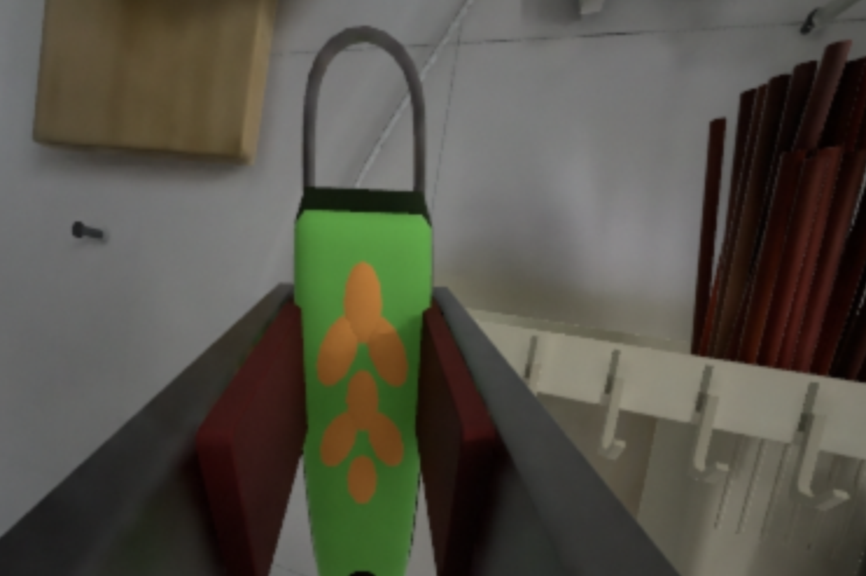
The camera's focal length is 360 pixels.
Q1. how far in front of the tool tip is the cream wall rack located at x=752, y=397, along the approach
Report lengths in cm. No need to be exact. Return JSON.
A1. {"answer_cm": 5}

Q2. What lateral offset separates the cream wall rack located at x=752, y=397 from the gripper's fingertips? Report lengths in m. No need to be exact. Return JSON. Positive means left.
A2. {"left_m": -0.16}

